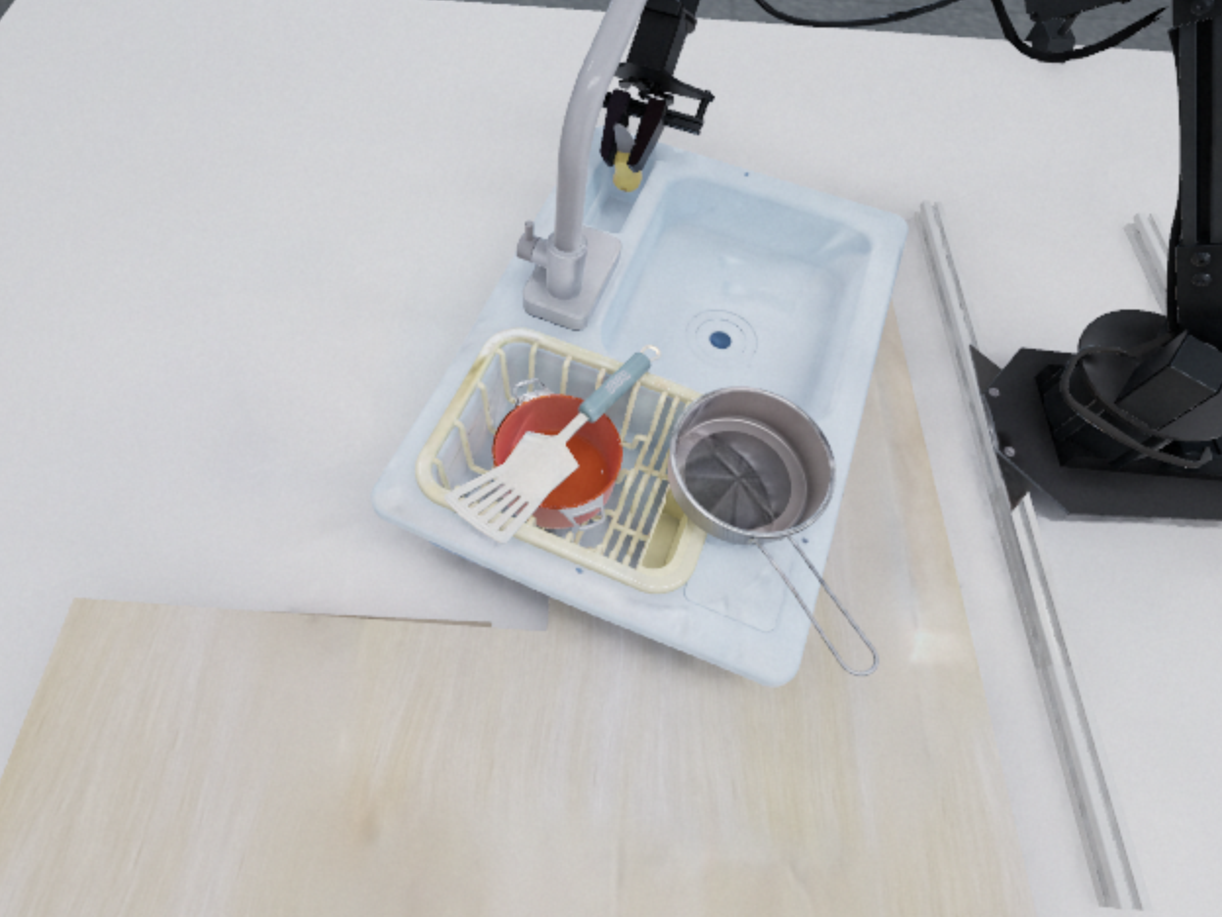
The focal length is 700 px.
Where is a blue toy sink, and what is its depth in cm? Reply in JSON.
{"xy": [702, 247], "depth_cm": 62.2}
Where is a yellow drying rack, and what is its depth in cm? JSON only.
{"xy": [678, 553], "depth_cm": 41.8}
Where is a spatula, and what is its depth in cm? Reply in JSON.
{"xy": [535, 479], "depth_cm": 43.8}
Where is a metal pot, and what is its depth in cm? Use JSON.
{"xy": [737, 477], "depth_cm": 44.2}
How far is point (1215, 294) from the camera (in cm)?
43.3
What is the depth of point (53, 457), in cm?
55.2
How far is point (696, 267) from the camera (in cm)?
61.2
